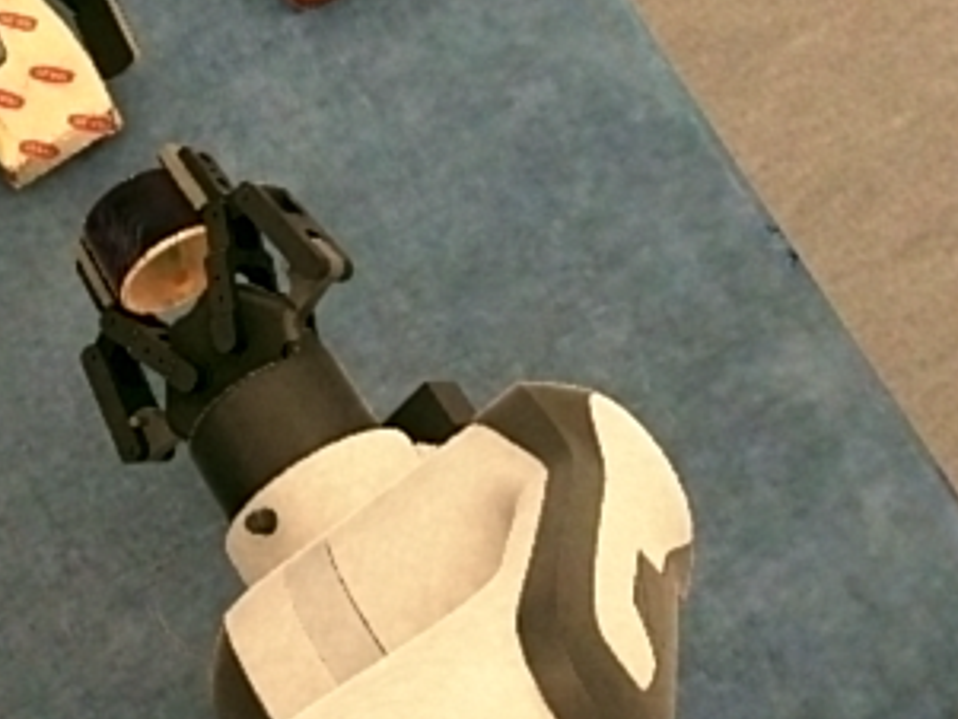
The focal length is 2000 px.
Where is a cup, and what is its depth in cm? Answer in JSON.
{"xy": [141, 208], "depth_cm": 87.9}
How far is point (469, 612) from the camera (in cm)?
55.6
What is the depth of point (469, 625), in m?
0.545
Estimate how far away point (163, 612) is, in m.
1.016
